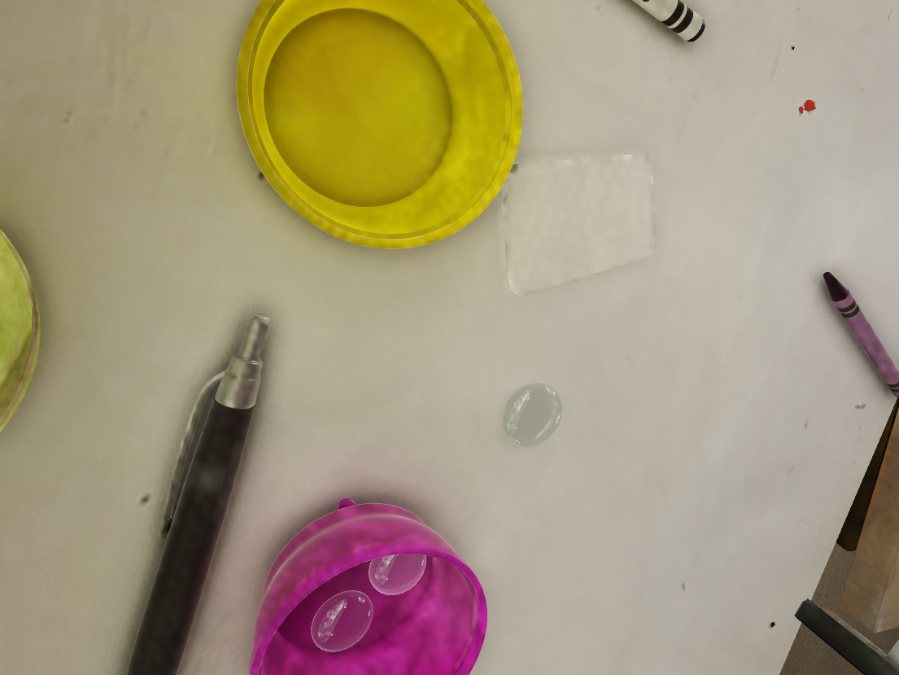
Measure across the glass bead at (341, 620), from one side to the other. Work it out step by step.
Actual span: about 1.5 cm
Edges: (324, 603), (360, 639)
Span in the image = sqrt((360 - 324)^2 + (639 - 603)^2) = 51 px
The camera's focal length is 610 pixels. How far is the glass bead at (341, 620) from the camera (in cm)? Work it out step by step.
Depth = focal length * actual span / span in the image = 610 * 1.5 / 51 = 17.9 cm
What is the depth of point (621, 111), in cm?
19.0
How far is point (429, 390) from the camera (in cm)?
18.0
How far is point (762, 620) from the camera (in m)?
0.287
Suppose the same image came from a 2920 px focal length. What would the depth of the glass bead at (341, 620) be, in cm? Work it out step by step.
Depth = focal length * actual span / span in the image = 2920 * 1.5 / 51 = 85.9 cm
